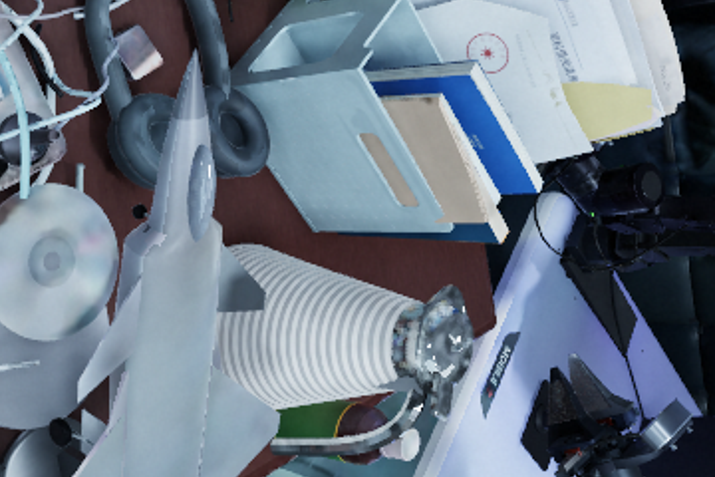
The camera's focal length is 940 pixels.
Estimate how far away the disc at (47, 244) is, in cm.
70.5
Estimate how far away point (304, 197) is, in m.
0.99
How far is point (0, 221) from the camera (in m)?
0.68
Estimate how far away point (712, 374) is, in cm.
206.1
